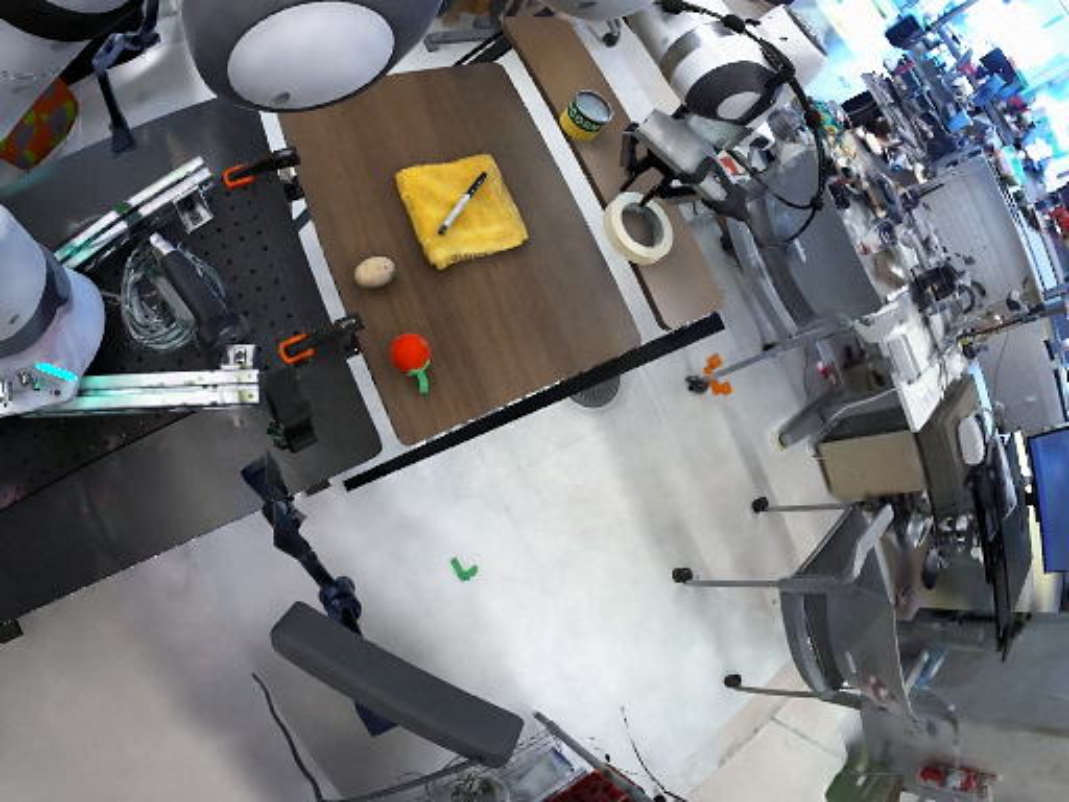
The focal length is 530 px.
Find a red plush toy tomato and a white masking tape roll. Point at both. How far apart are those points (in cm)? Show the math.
Red plush toy tomato: at (408, 347), depth ≈ 68.7 cm
White masking tape roll: at (627, 245), depth ≈ 73.2 cm
Difference in the image plane ≈ 33.7 cm
Depth difference = 73.2 − 68.7 = 4.5 cm
Distance = √(difference in the image plane² + depth difference²) = √(33.7² + 4.5²) = 34.0 cm
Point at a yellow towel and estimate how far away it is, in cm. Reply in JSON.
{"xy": [483, 218], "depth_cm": 79.9}
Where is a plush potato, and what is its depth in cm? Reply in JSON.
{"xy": [368, 270], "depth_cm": 70.1}
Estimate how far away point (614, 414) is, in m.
1.70
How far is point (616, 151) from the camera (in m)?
0.80
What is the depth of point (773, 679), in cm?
180.6
